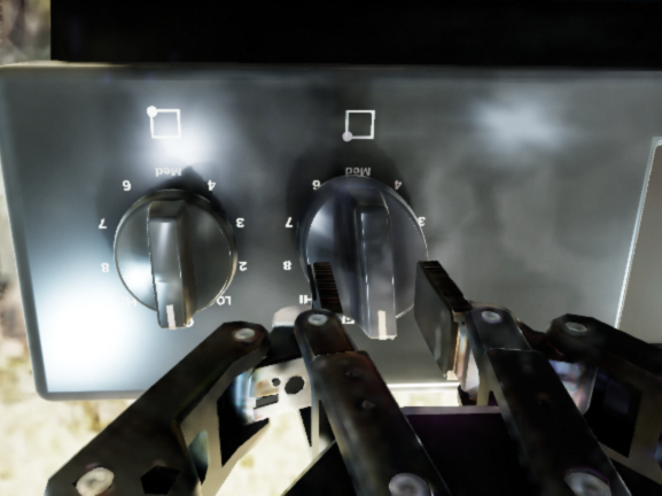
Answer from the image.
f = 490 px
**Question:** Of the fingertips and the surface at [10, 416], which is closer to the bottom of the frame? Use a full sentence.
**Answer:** The surface at [10, 416] is closer to the bottom edge than the fingertips.

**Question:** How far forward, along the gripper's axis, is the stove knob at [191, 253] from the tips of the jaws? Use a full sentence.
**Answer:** To be level with the stove knob at [191, 253], the gripper must still advance 17 mm.

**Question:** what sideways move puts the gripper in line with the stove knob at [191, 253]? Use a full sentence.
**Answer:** The left/right displacement of the stove knob at [191, 253] relative to the tool tip is 65 mm left.

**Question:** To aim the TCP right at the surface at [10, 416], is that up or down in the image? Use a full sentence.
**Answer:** In my own camera frame, to point at the surface at [10, 416] I have to go down.

